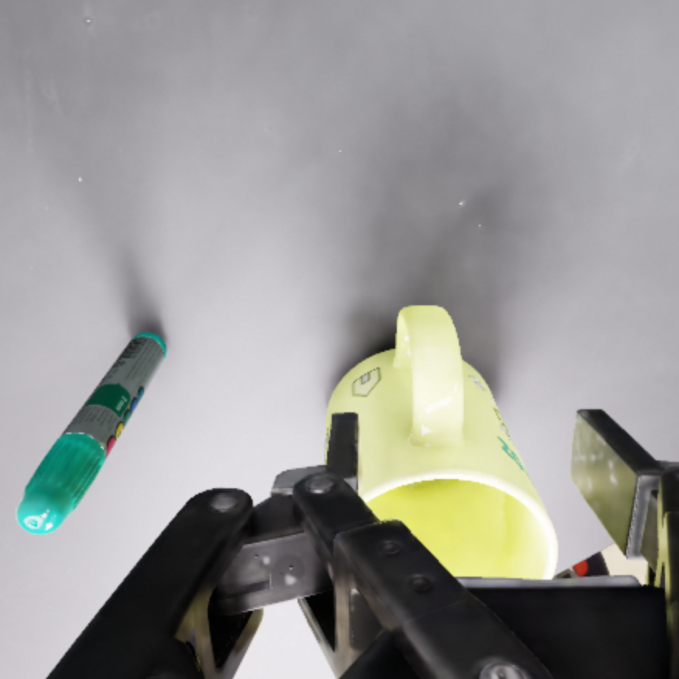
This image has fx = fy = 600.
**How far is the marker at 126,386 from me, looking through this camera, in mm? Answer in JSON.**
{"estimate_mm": 235}

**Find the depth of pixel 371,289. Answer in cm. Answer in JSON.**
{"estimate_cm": 27.0}

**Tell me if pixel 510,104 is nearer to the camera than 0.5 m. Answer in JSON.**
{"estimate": true}

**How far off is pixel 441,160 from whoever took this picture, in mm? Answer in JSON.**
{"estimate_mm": 246}

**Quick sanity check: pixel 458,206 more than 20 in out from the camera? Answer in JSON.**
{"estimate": false}

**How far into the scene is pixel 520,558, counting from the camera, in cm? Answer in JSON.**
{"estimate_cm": 23.6}

